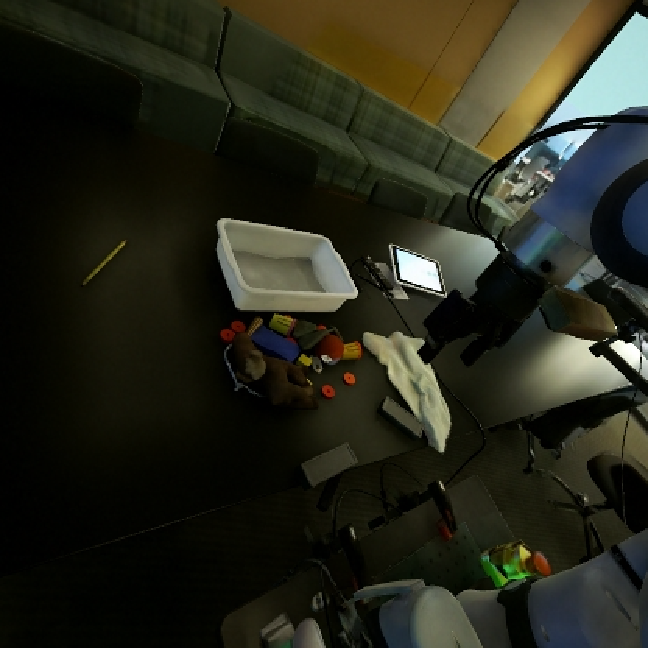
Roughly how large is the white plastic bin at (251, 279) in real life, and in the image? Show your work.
Physical size ≈ 35.8 cm
Edges: (220, 264), (344, 264)
Size in pixels = 344 − 220 = 124 px
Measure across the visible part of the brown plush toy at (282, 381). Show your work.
Physical size ≈ 21.8 cm
Edges: (233, 354), (319, 402)
Size in pixels = √((319 − 233)² + (402 − 354)²) = 98 px
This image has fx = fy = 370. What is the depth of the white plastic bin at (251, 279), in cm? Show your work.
Depth = focal length × physical size ÷ size in pixels = 370 × 35.8 ÷ 124 = 106.8 cm
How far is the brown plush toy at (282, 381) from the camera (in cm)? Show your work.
Depth = focal length × physical size ÷ size in pixels = 370 × 21.8 ÷ 98 = 82.3 cm
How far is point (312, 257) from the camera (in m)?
1.227
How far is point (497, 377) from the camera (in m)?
1.403
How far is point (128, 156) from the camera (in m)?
1.104
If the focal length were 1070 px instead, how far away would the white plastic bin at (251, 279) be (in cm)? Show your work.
Depth = focal length × physical size ÷ size in pixels = 1070 × 35.8 ÷ 124 = 308.9 cm
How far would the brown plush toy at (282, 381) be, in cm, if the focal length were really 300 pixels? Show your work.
Depth = focal length × physical size ÷ size in pixels = 300 × 21.8 ÷ 98 = 66.7 cm
